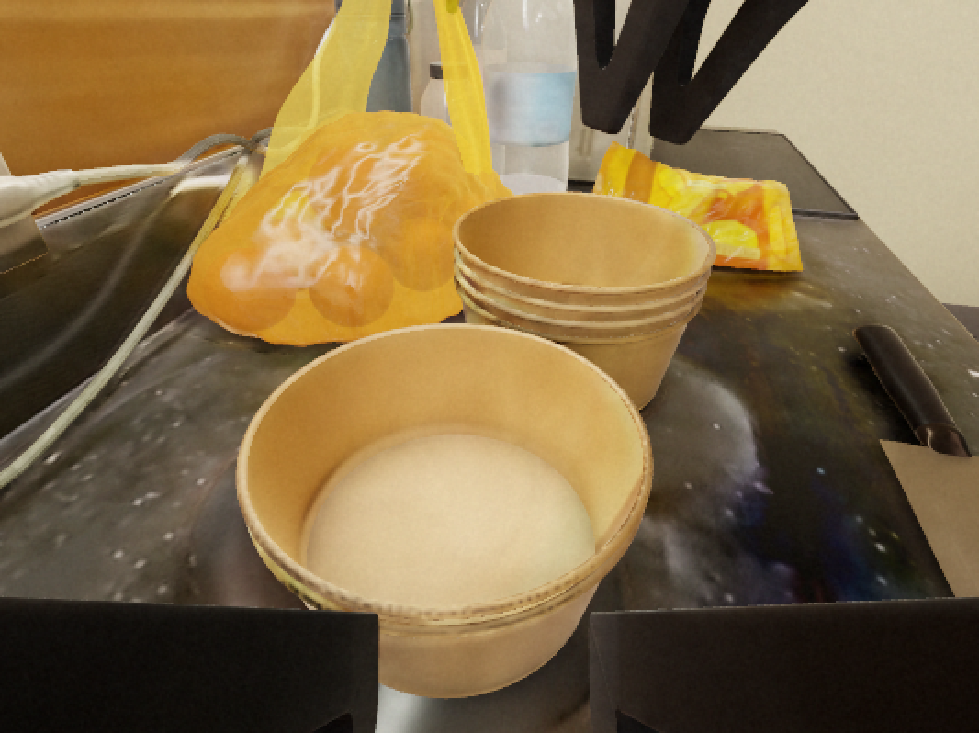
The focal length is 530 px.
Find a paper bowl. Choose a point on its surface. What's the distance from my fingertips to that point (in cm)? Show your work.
Where the fingertips would meet: pixel (483, 664), depth ≈ 7.3 cm
Paper bowl: pixel (381, 487), depth ≈ 24.0 cm
Forward = object depth - fingertip depth = 24.0 - 7.3 = 16.7 cm
Right of the fingertips ≈ -4.6 cm
Down from the fingertips ≈ 1.4 cm
Straight-line distance = sqrt(forward^2 + right^2 + down^2) = sqrt(16.7^2 + (-4.6)^2 + 1.4^2) = 17.4 cm
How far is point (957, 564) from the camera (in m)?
0.217
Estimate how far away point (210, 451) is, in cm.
27.5
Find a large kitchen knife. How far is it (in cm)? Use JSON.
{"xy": [972, 498], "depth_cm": 24.4}
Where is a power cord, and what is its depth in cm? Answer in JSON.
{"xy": [125, 173], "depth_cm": 27.2}
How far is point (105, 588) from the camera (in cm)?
21.2
